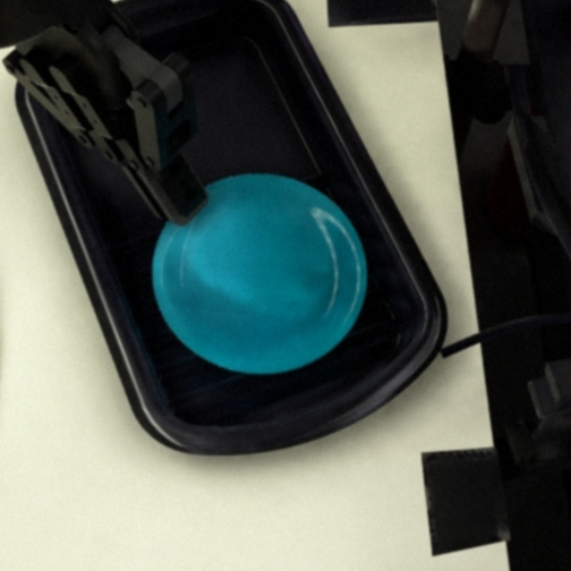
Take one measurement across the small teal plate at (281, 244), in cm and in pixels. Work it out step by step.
Real size ≈ 10.1 cm
Edges: (185, 345), (335, 205)
Apparent size = √((335 - 185)² + (345 - 205)²) = 205 px
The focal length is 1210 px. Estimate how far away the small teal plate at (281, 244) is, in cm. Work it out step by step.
Distance = focal length · real size / apparent size = 1210 · 10.1 / 205 = 59.6 cm
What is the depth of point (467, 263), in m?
0.60
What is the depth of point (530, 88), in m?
0.71
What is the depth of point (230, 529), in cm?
55.2
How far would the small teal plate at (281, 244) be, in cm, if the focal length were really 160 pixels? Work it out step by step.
Distance = focal length · real size / apparent size = 160 · 10.1 / 205 = 7.9 cm
